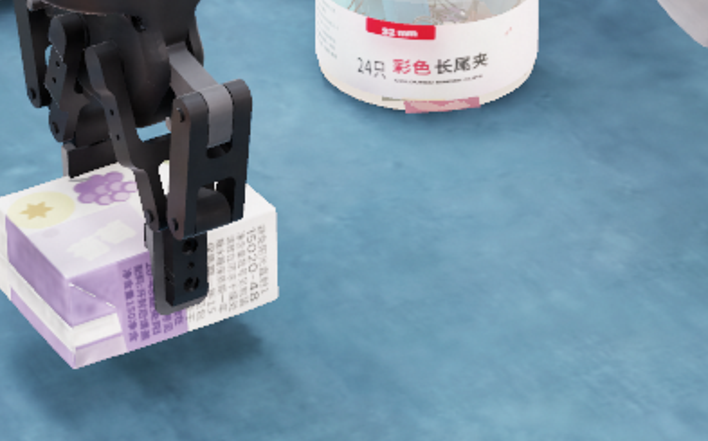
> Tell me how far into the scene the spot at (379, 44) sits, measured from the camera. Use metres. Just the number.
1.085
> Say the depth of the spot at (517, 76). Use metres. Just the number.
1.111
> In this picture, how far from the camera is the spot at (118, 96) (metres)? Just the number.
0.861
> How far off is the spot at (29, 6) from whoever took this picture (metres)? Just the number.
0.916
